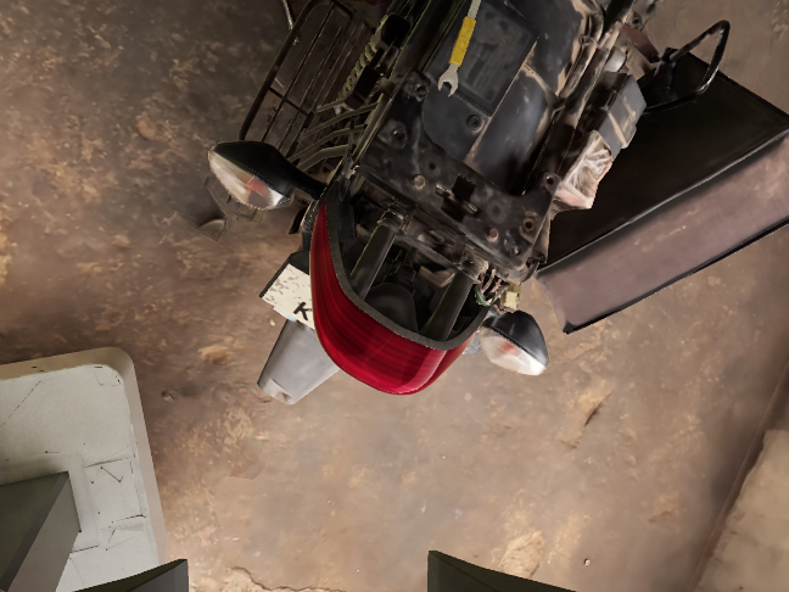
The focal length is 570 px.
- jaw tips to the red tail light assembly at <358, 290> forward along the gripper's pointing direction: 13.6 inches
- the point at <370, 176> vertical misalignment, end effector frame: 6.9 inches up
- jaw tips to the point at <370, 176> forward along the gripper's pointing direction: 15.5 inches
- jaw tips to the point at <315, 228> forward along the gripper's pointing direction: 15.6 inches
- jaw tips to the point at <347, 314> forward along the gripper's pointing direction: 13.2 inches
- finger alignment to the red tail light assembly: 1.5 inches to the right, 2.7 inches up
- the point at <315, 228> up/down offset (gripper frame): 4.9 inches up
